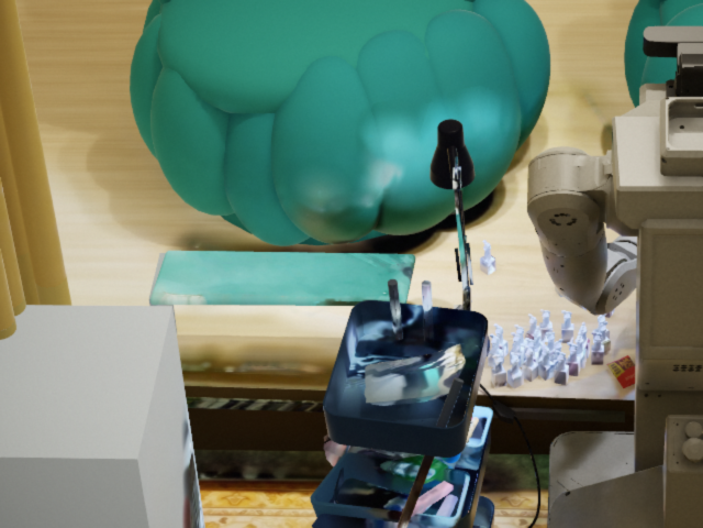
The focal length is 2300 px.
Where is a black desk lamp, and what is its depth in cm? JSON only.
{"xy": [458, 166], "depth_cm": 434.5}
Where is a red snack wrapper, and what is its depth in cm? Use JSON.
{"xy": [620, 370], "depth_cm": 451.5}
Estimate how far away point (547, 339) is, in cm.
453.0
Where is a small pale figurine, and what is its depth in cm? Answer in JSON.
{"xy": [546, 374], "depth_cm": 451.6}
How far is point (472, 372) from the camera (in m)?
4.07
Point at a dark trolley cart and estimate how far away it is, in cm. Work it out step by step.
Position in the image: (430, 446)
Opposite edges: (323, 403), (475, 403)
Apparent size = 475 - 323 = 152 px
Actual size ≈ 26.1 cm
Depth = focal length · actual size / apparent size = 2300 · 26.1 / 152 = 394.9 cm
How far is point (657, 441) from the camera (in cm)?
404.4
